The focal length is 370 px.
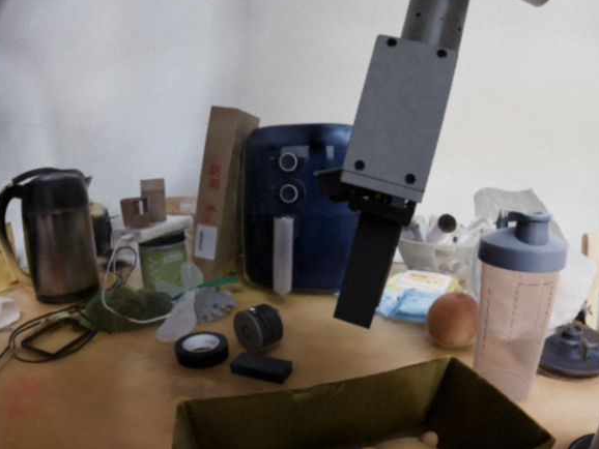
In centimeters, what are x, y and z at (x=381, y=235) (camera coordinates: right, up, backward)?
(5.1, -0.7, -22.5)

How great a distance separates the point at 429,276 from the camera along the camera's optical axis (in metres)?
0.614

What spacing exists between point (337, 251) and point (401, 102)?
463 mm

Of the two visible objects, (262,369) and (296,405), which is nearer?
(296,405)

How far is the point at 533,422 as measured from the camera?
0.571ft

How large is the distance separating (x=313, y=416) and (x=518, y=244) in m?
0.222

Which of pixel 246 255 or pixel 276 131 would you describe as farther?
pixel 246 255

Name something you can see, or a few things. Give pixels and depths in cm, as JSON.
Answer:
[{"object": "black block", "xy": [264, 364], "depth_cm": 39.1}, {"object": "black tape roll", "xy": [193, 338], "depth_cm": 45.3}, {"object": "round fruit", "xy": [451, 307], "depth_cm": 41.3}]

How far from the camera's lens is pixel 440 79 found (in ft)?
0.540

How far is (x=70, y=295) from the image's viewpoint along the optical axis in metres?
0.605

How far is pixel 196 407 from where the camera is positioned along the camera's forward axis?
235 mm

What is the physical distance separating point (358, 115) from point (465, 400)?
0.750 ft

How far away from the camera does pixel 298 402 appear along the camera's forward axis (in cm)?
25.3

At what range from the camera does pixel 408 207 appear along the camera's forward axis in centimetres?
20.0

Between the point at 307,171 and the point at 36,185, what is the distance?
505 millimetres

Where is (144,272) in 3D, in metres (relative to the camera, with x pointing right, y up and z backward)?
(-0.289, -0.087, -0.639)

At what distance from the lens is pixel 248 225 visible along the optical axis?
0.668 metres

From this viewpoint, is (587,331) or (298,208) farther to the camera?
(298,208)
